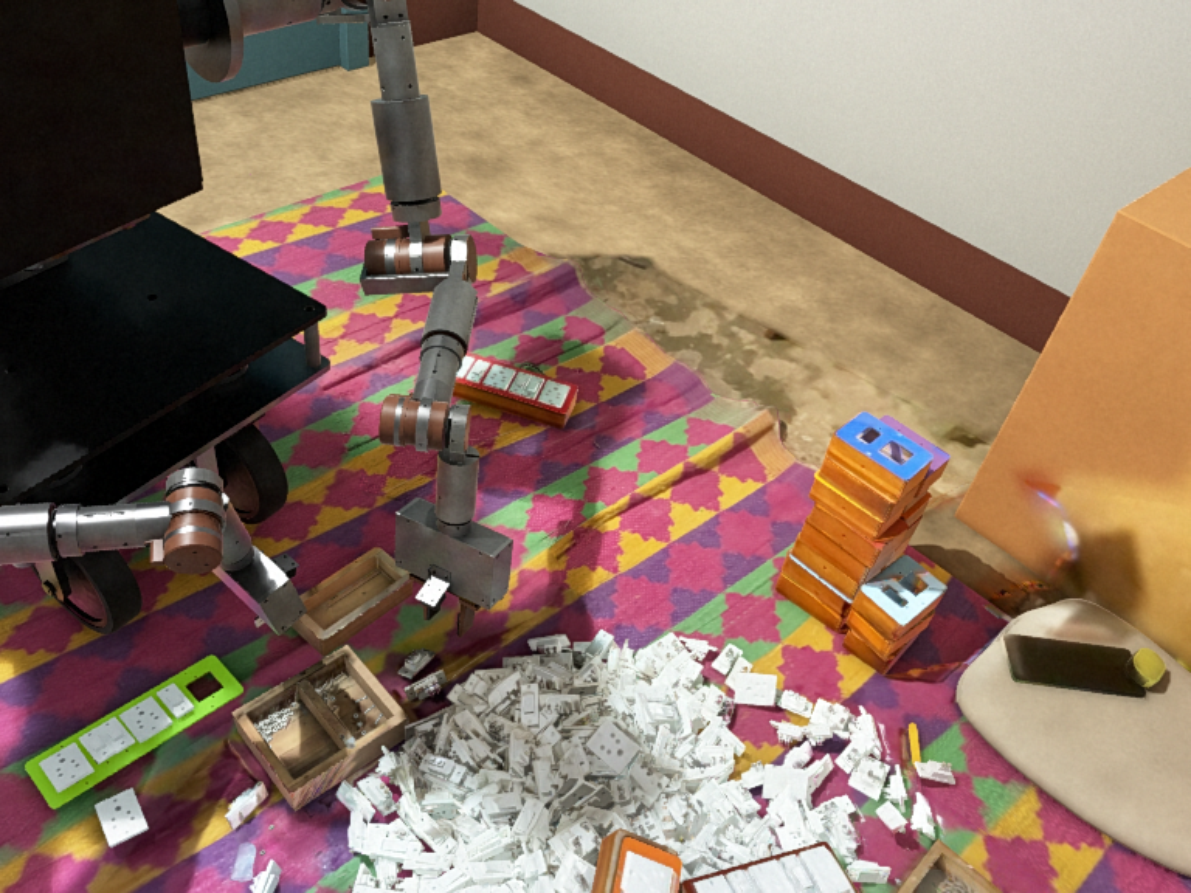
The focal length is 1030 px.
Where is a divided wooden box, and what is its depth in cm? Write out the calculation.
Location: (314, 757)
Opposite edges: (260, 763), (381, 684)
Span in the image = sqrt((381 - 260)^2 + (763 - 684)^2) = 145 px
Real span ≈ 17.0 cm
Distance from the camera = focal length * real span / span in the image = 1030 * 17.0 / 145 = 120.8 cm
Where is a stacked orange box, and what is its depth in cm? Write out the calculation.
Location: (881, 509)
Opposite edges: (822, 478), (907, 503)
Span in the image = sqrt((907 - 822)^2 + (503 - 478)^2) = 89 px
Real span ≈ 11.9 cm
Distance from the camera = focal length * real span / span in the image = 1030 * 11.9 / 89 = 137.7 cm
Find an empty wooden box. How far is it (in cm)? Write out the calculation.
Location: (377, 586)
Opposite edges: (333, 575), (368, 626)
Span in the image = sqrt((368 - 333)^2 + (626 - 575)^2) = 62 px
Real span ≈ 8.9 cm
Distance from the camera = focal length * real span / span in the image = 1030 * 8.9 / 62 = 147.9 cm
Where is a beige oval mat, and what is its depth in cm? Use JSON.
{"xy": [1066, 732], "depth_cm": 142.0}
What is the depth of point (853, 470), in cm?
138.9
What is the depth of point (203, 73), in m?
1.20
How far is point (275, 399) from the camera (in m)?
1.33
